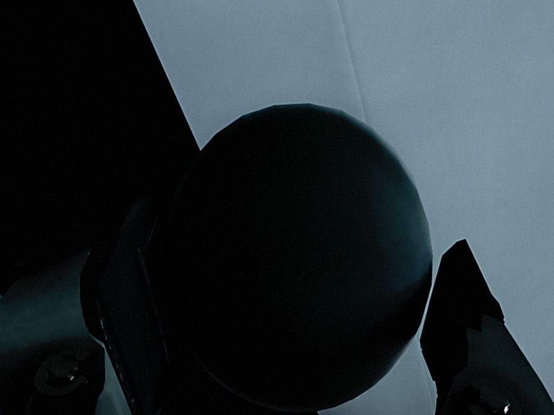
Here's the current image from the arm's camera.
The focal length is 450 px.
The spot at [250, 2] appears at a camera distance of 13.1 centimeters.
The spot at [193, 273] lies at roughly 10.4 centimeters from the camera.
In camera coordinates, the spot at [3, 297] has a depth of 8.0 centimeters.
Depth-wise, of the spot at [485, 76] and the spot at [140, 307], the nearer is the spot at [140, 307].
The z-distance from the camera to the spot at [115, 107] is 15.2 centimeters.
The scene depth at the spot at [425, 313] is 19.0 centimeters.
As the crow flies, the spot at [250, 2] to the spot at [193, 273] is 8.1 centimeters.
